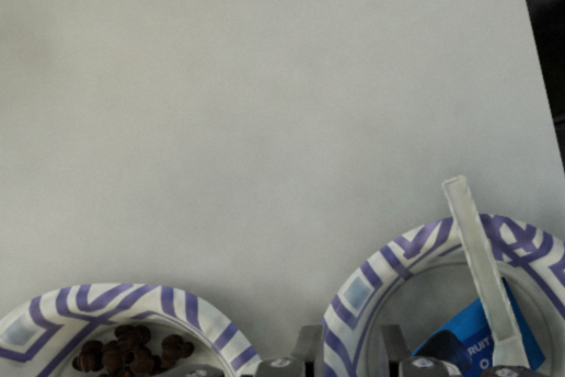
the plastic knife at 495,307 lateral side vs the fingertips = Right.
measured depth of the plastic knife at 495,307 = 198 millimeters.
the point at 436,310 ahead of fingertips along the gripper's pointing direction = 75 millimeters.
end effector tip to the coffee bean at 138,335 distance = 121 millimeters.
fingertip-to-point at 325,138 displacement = Left 12 millimeters; up 85 millimeters; forward 77 millimeters.
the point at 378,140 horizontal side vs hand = Right.
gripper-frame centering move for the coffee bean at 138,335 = Left 102 millimeters; down 12 millimeters.
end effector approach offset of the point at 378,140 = 77 millimeters.
